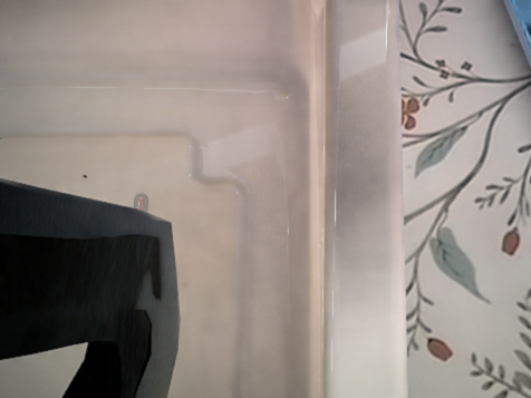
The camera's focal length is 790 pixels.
**For this frame, decide whether the end effector is aligned with the point at [314, 350] to within 50 millimetres. (yes/no)**
no

**In the wrist camera image, what side-to-side and up-down translation aligns the tool tip with the point at [37, 369]? Use millimeters.**
left by 117 millimetres, down by 110 millimetres

**how much further does the gripper need to advance to be level with the point at [37, 369]
Use millimeters.**
169 millimetres

**Is the point at [314, 350] still farther away than 280 millimetres along the line the tool tip is pointing? (yes/no)**
no

